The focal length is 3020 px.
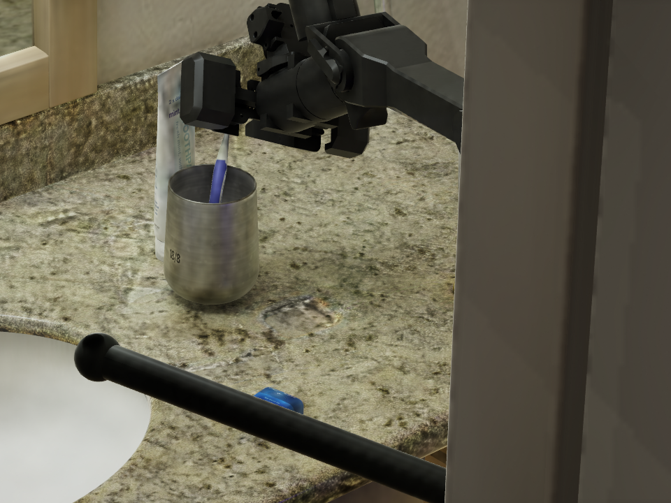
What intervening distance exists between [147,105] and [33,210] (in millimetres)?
177

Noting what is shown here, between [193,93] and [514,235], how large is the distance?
165.5 centimetres

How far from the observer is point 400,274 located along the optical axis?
9.121 ft

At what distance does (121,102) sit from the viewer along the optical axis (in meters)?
2.942

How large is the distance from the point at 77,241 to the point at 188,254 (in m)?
0.177

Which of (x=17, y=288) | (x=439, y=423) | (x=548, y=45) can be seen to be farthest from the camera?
(x=17, y=288)

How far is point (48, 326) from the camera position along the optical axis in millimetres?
2685

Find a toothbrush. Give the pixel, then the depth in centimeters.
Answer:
(221, 168), 270.9 centimeters

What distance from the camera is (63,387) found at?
271.1 cm

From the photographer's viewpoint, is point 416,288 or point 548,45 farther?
point 416,288

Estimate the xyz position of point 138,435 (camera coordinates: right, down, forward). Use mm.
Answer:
(-172, 160, 2626)

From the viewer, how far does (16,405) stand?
2.731m

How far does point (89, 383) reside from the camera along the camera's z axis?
269.4 centimetres

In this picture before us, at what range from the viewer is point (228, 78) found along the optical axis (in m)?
2.620

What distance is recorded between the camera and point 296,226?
2857 mm

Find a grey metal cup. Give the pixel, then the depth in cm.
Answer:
(210, 271), 268.2 cm

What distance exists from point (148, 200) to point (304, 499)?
1.693 feet

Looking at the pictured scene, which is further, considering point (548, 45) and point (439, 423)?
point (439, 423)

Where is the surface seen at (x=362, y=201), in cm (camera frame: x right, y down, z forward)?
(2.6, -4.8, 290.7)
